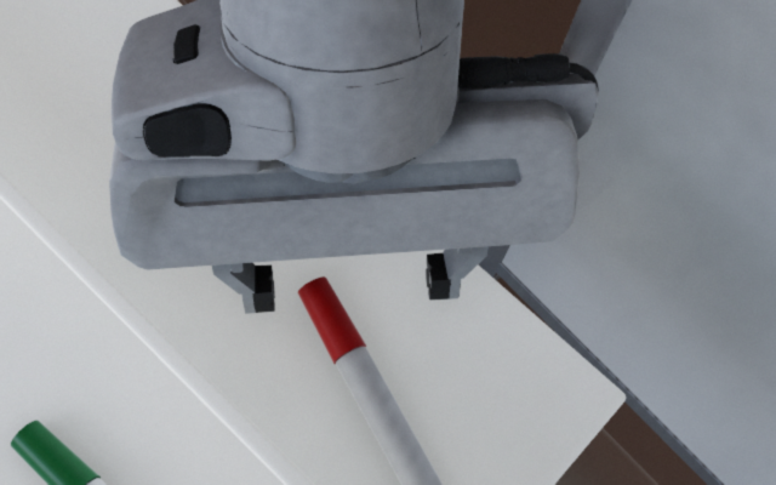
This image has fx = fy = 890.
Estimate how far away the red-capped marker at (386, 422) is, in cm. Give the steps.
Actual size ≈ 1.8 cm
Edges: (372, 431), (403, 413)
Size in the image = √((403 - 372)² + (431 - 413)²) = 36 px
Distance = focal length × actual size / size in the image = 890 × 1.8 / 36 = 44.5 cm
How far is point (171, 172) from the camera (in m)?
0.340
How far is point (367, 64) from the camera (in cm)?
29.3
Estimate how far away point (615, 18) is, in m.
0.570
